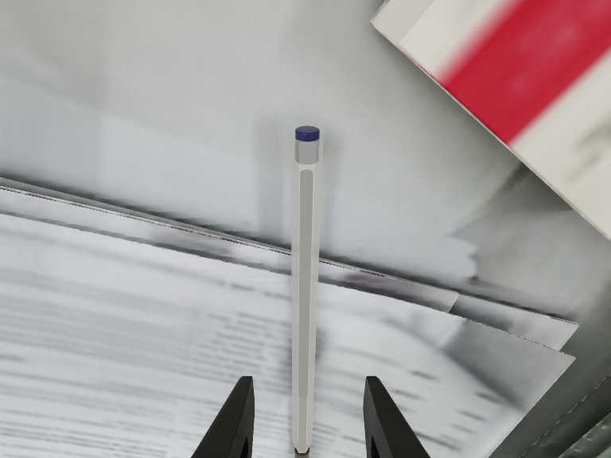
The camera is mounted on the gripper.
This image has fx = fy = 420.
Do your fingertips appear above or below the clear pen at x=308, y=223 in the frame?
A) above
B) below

B

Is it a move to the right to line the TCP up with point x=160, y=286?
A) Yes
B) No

B

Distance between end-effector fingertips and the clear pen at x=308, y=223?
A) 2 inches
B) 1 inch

A

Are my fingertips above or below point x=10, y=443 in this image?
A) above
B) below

A

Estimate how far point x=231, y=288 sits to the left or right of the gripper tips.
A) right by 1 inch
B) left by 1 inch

B

